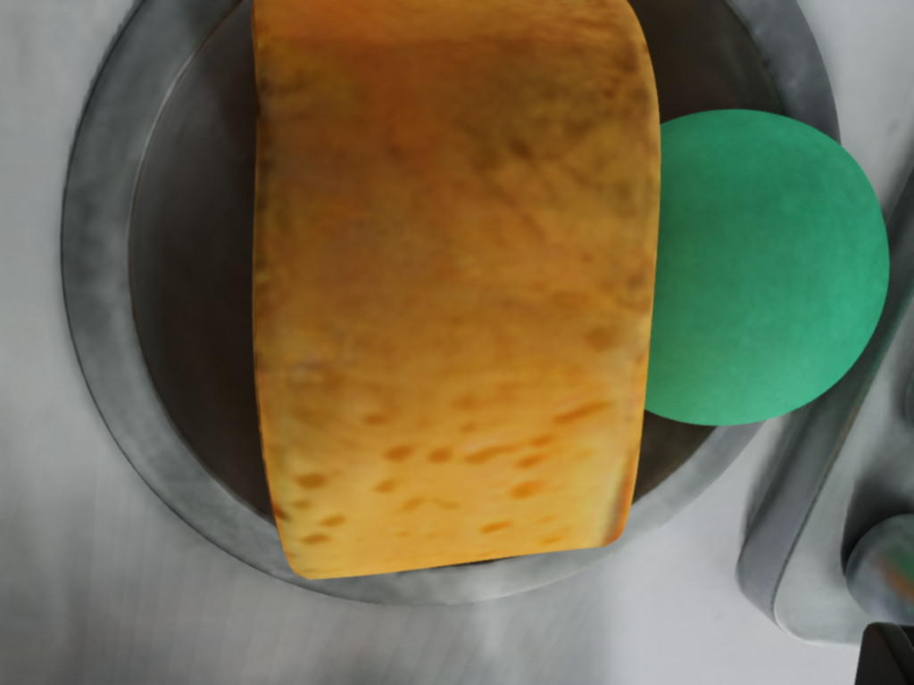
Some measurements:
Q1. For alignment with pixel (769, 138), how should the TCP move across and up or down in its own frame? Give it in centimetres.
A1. 6.2 cm to the right, 3.1 cm up.

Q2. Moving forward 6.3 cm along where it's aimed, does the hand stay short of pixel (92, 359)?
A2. Yep.

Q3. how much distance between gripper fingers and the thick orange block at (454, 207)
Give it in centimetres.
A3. 5.7 cm.

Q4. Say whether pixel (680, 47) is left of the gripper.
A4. Nope.

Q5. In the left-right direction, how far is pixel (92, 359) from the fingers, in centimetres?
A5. 6.5 cm to the left.

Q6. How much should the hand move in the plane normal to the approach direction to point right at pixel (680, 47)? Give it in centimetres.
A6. 5.3 cm to the right, 4.1 cm up.

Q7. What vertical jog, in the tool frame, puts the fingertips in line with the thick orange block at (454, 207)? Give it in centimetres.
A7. 3.3 cm up.

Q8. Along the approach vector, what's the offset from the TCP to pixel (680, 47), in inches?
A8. 5.6 in.

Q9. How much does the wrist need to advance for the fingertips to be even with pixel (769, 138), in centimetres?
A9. 9.7 cm.

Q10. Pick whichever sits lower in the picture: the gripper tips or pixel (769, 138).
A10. The gripper tips.

